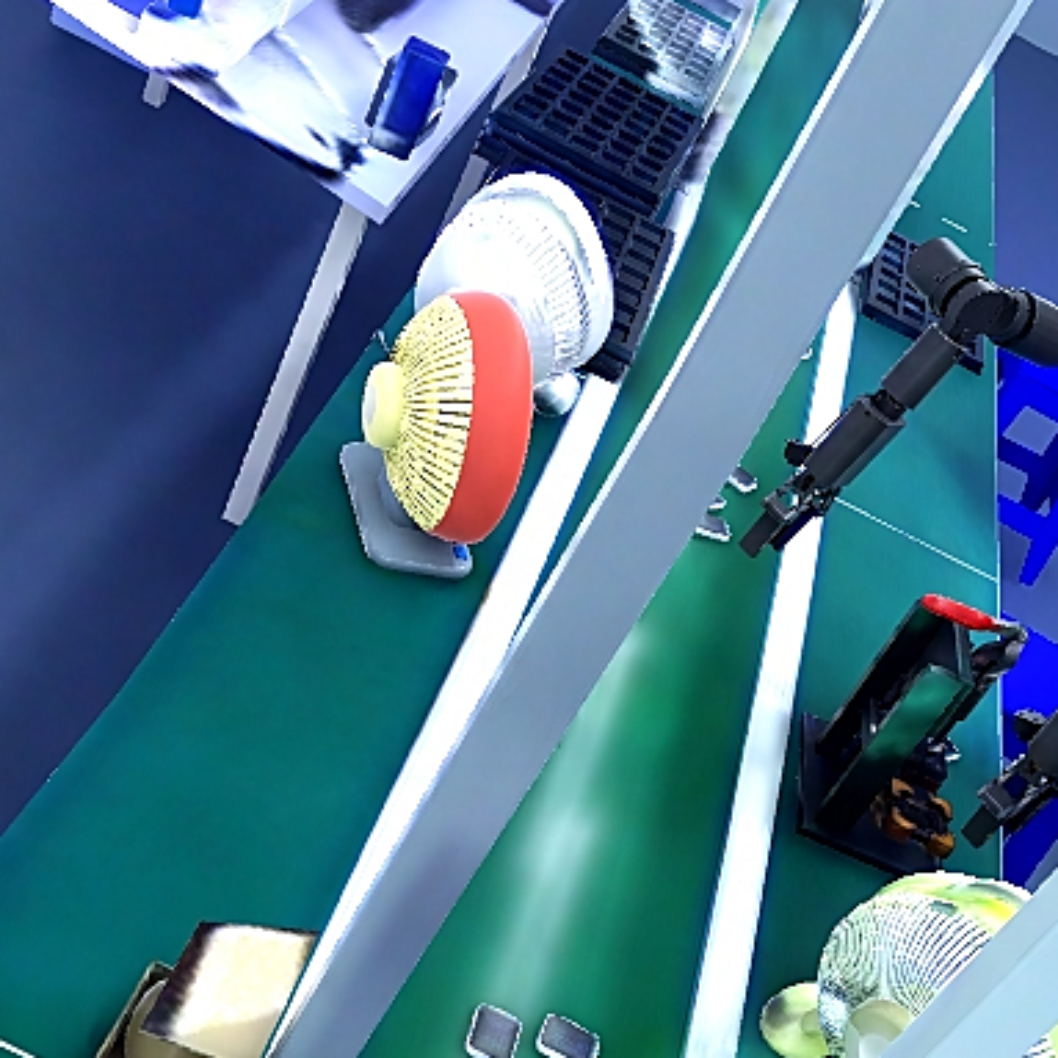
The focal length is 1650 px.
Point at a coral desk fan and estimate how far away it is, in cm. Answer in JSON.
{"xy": [476, 443], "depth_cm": 155.3}
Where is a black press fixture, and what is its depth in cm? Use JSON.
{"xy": [890, 785], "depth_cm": 168.8}
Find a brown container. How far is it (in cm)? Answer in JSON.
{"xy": [156, 1042], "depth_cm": 108.4}
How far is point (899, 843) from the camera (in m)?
1.643
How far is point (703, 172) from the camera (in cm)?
275.1
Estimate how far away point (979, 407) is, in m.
2.590
